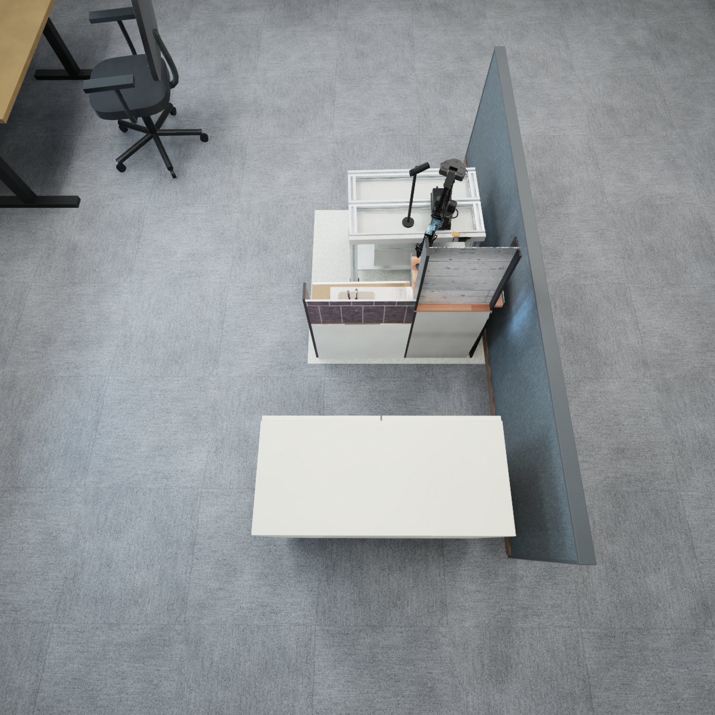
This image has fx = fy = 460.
deeper of the spot at (425,657) and the spot at (581,324): the spot at (581,324)
larger camera distance the spot at (104,289) or the spot at (388,306): the spot at (104,289)
distance from camera to the spot at (130,314): 2.69m
depth diff the spot at (320,200) - the spot at (548,415): 1.28m
the spot at (548,415) / the spot at (388,306) distance: 0.79m
measured distance the spot at (581,324) to the spot at (104,289): 2.83m
